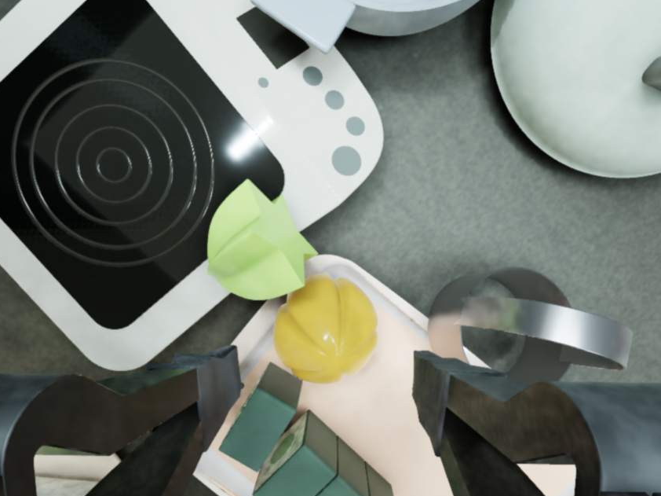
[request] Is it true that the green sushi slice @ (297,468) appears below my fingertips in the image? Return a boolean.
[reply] True.
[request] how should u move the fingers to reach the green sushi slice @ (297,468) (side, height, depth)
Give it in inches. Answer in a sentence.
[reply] Shift 0.6 inches to the left, 2.4 inches down and 1.6 inches forward.
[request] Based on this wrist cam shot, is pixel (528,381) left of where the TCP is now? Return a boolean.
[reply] False
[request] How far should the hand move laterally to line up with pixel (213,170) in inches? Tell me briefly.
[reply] Roughly 2.0 inches to the left.
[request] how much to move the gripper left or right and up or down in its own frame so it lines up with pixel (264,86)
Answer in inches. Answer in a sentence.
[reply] The sideways and vertical offset from the gripper's axis to pixel (264,86) is 1.1 inches to the left and 4.4 inches up.
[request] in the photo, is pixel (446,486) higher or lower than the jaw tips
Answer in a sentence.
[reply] Pixel (446,486) is lower in the photo.
